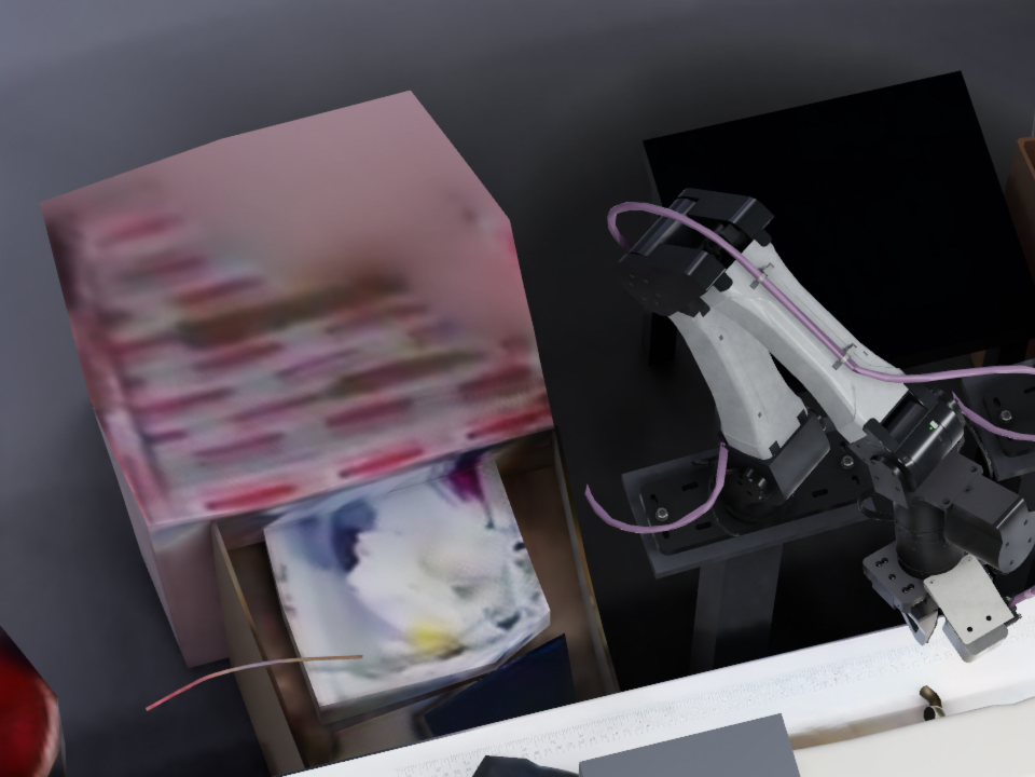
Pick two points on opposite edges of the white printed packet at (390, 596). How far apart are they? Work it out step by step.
Physical size ≈ 25.0 cm
Endpoints: (287, 629), (528, 553)
Apparent size = √((528 − 287)² + (629 − 553)²) = 253 px
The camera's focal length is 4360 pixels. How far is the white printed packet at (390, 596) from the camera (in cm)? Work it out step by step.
Distance = focal length × physical size ÷ apparent size = 4360 × 25.0 ÷ 253 = 430.8 cm
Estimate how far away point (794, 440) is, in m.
3.78
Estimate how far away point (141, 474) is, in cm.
429.4
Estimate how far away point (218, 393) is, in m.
4.34
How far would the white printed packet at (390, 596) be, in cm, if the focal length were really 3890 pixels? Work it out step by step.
Distance = focal length × physical size ÷ apparent size = 3890 × 25.0 ÷ 253 = 384.4 cm
